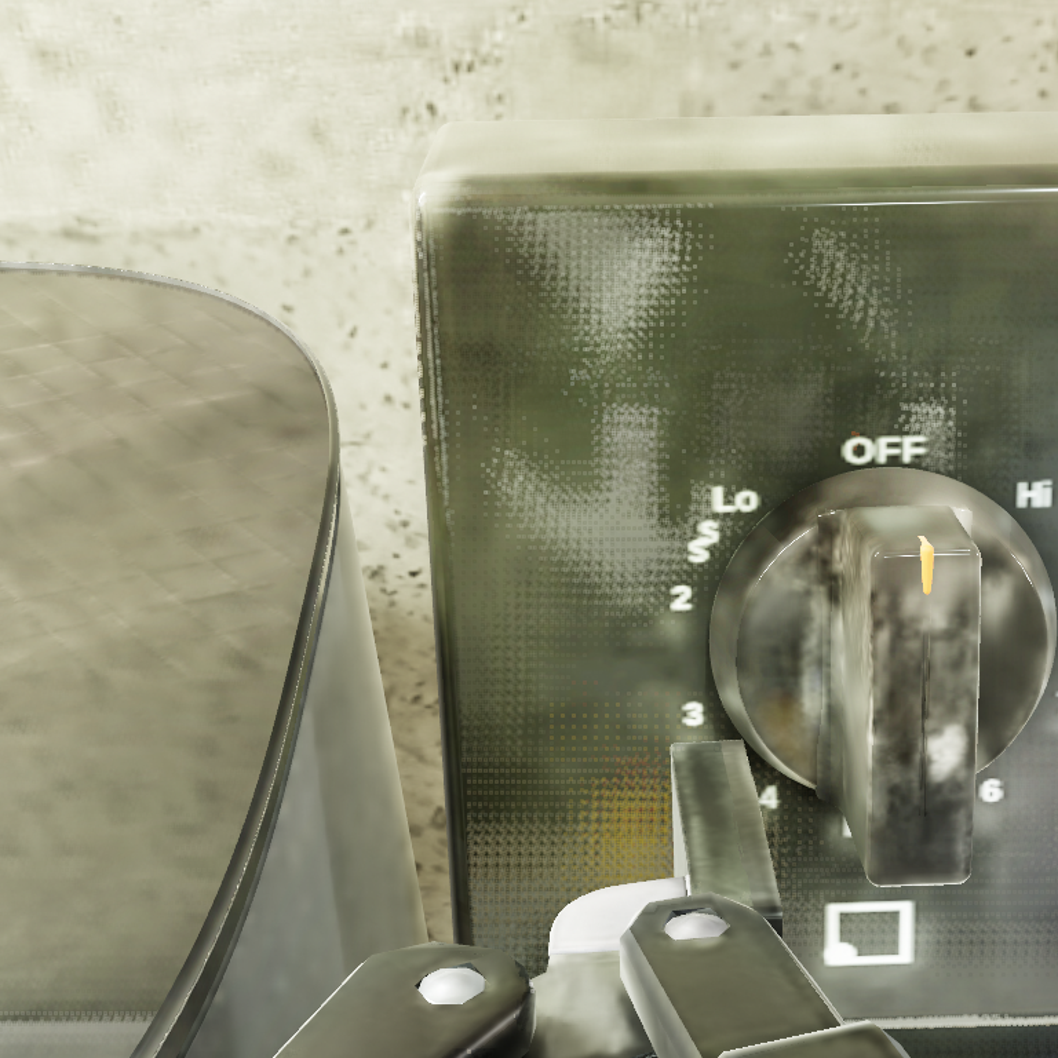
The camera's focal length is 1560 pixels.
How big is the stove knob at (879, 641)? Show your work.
True size ≈ 5.3 cm
Opposite edges: (817, 797), (946, 476)
Apparent size = √((946 − 817)² + (797 − 476)²) = 346 px
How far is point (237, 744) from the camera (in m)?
0.192
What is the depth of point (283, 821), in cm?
19.3
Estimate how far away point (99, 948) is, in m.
0.165
